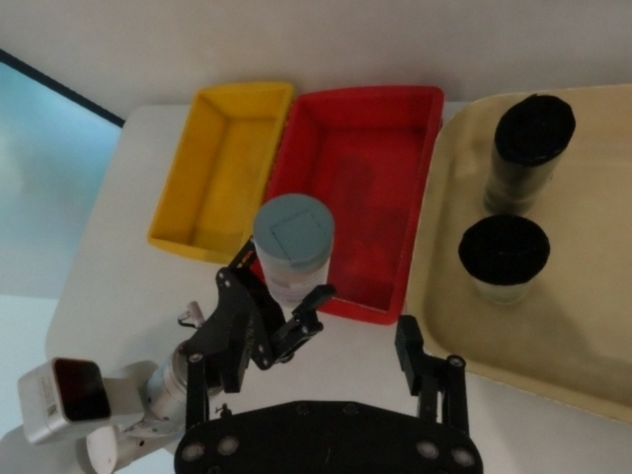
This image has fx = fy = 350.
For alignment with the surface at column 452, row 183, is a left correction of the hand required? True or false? false
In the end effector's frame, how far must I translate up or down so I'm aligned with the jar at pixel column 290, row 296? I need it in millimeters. It's 29 millimeters down in the gripper's frame.
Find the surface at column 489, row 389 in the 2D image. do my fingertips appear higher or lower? The fingertips are higher in the 2D image.
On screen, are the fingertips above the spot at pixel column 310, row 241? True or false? False.
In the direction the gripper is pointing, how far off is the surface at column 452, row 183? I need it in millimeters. 242 millimeters.
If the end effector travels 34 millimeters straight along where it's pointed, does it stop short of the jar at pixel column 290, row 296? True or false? true
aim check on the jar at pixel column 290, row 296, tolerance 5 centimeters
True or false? true
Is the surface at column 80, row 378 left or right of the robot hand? Hmm, left.
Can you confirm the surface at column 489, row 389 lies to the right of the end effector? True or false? true
